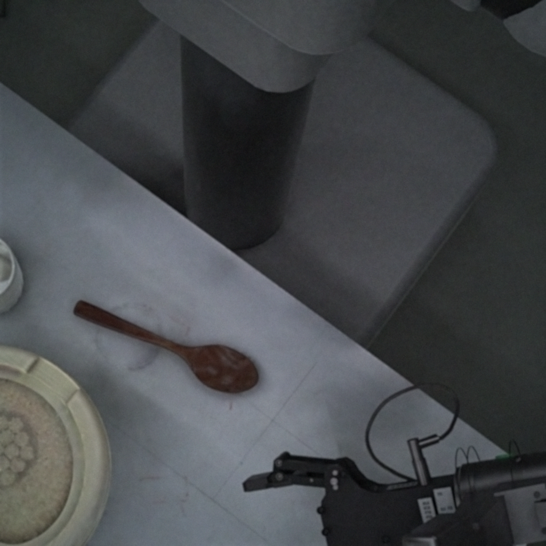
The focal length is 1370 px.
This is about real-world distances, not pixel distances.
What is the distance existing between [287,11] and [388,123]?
88.8 cm

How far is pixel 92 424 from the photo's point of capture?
1092 mm

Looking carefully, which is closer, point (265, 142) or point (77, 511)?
point (77, 511)

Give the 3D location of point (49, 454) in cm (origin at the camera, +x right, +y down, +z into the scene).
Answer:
(-17.9, 14.5, 109.4)

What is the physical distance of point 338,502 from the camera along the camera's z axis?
943 mm

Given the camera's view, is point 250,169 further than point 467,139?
No

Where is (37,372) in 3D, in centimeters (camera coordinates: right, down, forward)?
(-19.0, 8.1, 110.6)

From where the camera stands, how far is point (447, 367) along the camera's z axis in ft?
6.435

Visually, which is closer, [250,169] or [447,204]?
[250,169]

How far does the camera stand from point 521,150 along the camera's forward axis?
205.8 cm

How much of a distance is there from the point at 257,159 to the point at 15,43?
805mm

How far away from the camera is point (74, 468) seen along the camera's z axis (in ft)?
3.574

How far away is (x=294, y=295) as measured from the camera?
66.77 inches

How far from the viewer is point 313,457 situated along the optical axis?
96.3cm

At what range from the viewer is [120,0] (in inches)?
81.87

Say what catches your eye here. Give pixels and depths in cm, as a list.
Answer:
- brown wooden spoon (217, 375): 125.6 cm

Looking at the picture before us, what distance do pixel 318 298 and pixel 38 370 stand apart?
641mm

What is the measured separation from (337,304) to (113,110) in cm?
37.8
